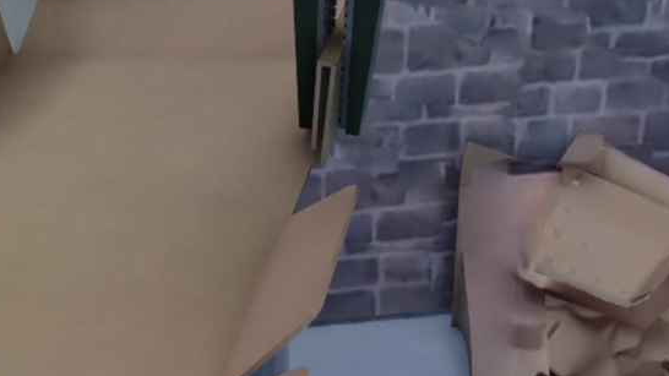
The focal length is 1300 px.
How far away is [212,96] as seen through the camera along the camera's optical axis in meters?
0.497

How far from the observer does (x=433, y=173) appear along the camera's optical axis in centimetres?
162.0

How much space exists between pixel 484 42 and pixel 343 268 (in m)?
0.339

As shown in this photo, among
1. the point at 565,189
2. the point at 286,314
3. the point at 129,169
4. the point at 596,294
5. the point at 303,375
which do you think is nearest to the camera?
the point at 303,375

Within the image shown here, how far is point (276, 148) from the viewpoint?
1.483 feet

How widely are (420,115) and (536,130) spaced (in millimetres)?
151

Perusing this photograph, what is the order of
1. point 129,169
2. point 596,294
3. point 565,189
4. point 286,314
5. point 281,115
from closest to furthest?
1. point 286,314
2. point 129,169
3. point 281,115
4. point 596,294
5. point 565,189

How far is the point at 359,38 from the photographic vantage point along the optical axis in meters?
0.428

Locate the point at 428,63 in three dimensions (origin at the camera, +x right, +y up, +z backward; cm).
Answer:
(11.2, 14.9, -155.5)

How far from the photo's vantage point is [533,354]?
1.560 metres

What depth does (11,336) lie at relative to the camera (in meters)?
0.356

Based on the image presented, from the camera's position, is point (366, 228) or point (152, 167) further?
point (366, 228)

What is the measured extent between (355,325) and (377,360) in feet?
0.273

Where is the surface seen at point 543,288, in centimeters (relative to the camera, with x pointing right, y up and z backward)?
(26.1, -12.5, -162.3)

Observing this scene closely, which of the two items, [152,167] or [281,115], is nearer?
[152,167]

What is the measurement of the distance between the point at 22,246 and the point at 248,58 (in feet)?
0.523

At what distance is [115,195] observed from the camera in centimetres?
42.8

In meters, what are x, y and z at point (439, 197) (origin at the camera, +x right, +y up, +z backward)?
(0.132, -0.012, -1.636)

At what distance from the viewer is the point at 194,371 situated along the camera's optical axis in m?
0.337

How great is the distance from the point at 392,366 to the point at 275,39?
44.02 inches

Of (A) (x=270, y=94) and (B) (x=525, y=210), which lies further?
(B) (x=525, y=210)

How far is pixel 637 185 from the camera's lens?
5.318 feet

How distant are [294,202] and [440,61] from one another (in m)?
1.159
